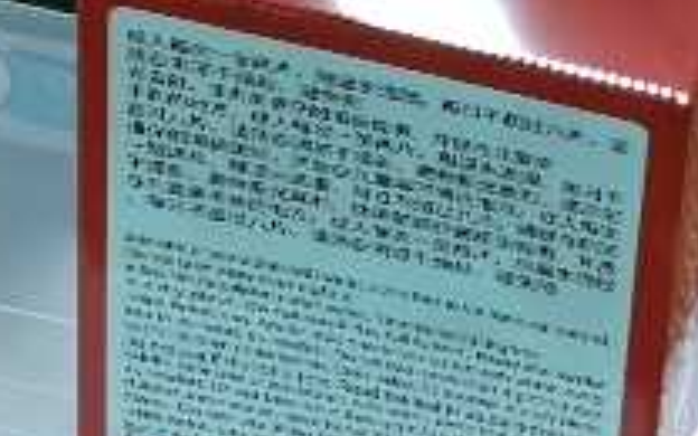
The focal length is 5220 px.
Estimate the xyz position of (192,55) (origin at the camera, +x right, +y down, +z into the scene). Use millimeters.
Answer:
(-17, -18, 566)

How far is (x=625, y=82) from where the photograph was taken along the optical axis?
0.552 meters

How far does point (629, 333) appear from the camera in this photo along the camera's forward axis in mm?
578

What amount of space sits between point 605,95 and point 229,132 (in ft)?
0.149

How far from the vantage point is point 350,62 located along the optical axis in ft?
1.836

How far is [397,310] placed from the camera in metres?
0.586

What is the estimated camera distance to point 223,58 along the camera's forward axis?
1.852 feet

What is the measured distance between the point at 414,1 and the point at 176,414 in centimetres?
7.3

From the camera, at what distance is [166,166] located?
0.579 m

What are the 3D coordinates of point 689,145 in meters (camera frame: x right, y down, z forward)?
(0.036, -0.008, 0.556)

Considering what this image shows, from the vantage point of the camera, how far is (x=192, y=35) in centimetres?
56.3

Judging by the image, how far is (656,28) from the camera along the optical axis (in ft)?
1.829

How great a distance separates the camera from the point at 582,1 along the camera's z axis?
0.560 m

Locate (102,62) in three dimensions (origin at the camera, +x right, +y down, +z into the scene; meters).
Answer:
(-0.027, -0.017, 0.570)
